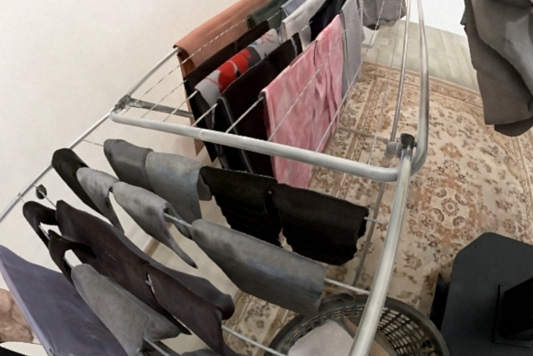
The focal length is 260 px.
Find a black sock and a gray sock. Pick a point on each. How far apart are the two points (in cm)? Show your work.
Black sock: at (303, 218), depth ≈ 23.2 cm
Gray sock: at (129, 200), depth ≈ 25.1 cm
Offset in the image plane ≈ 18.1 cm
Depth offset = 25.1 - 23.2 = 1.9 cm
Distance = sqrt(offset in the image plane^2 + depth offset^2) = sqrt(18.1^2 + 1.9^2) = 18.2 cm
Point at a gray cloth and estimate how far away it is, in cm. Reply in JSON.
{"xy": [517, 88], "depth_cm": 18.9}
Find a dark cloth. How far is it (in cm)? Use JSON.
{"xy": [64, 243], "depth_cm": 20.8}
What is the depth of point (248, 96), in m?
0.431
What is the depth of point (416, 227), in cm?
97.8
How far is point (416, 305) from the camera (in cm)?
79.7
